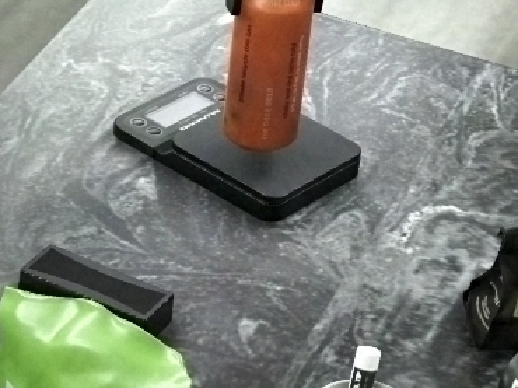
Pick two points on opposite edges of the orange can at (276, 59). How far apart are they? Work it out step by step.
Actual size ≈ 6.6 cm
Edge pixels: (229, 53), (306, 63)
Size in pixels = √((306 − 229)² + (63 − 53)²) = 78 px
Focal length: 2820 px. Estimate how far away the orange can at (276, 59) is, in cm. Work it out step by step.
Depth = focal length × actual size / size in pixels = 2820 × 6.6 / 78 = 238.6 cm
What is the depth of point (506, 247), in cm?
226.0
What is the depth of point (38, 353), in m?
1.95
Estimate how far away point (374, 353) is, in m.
2.08
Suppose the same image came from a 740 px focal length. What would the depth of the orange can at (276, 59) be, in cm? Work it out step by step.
Depth = focal length × actual size / size in pixels = 740 × 6.6 / 78 = 62.6 cm
